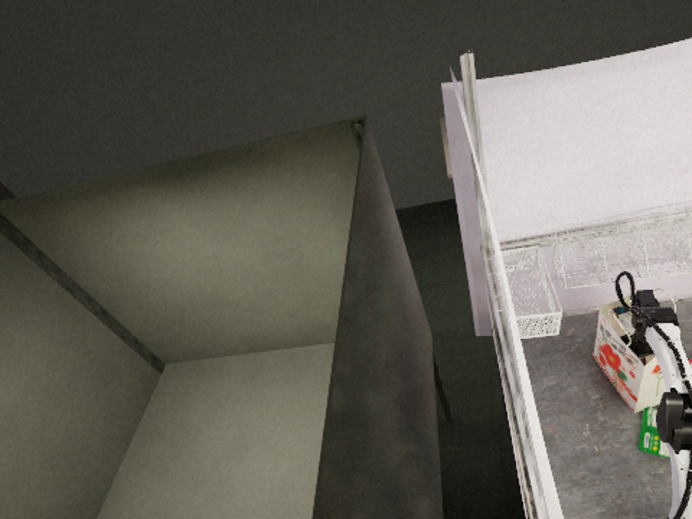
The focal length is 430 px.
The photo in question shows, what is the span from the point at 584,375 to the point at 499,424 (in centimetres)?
83.8

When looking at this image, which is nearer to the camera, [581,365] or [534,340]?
[581,365]

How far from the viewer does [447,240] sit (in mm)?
3073

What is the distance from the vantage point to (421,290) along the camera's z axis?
2811 mm

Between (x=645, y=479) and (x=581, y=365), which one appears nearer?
(x=645, y=479)

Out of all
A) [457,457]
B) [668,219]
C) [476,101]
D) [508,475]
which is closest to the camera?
[476,101]

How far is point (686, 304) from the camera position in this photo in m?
1.365

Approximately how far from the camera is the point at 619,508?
1.054 m

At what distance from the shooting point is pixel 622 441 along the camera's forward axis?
45.44 inches

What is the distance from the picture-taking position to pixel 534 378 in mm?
1369

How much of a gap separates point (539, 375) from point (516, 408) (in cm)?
50.8

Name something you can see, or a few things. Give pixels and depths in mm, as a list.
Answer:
- white paper bag (626, 381): 1146 mm

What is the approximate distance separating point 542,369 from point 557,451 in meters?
0.269

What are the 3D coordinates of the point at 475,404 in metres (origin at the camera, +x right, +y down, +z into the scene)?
(0.691, 0.743, 2.149)

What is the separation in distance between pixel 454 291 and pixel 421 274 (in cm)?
28.9

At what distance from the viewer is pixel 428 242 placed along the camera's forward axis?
311.4 centimetres

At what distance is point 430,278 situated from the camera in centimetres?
285.8

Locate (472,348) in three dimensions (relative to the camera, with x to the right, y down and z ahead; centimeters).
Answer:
(75.0, 50.3, 238.2)
